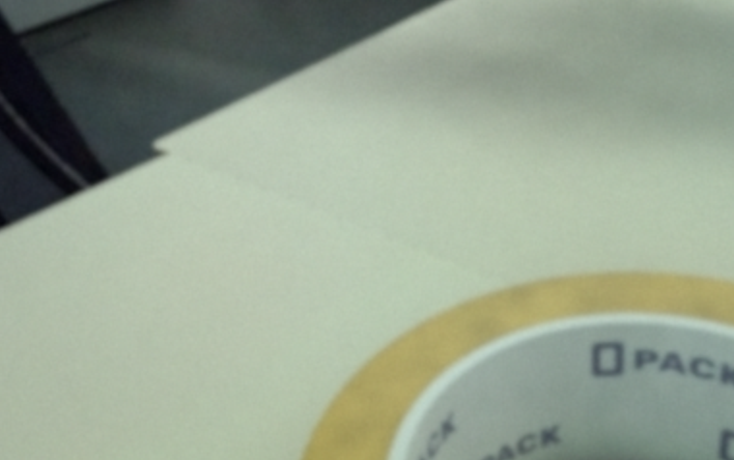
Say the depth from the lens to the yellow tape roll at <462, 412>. 163 millimeters
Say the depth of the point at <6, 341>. 260 millimeters
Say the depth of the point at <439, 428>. 157 millimeters
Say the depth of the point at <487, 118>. 349 millimeters
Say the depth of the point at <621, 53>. 390 millimeters
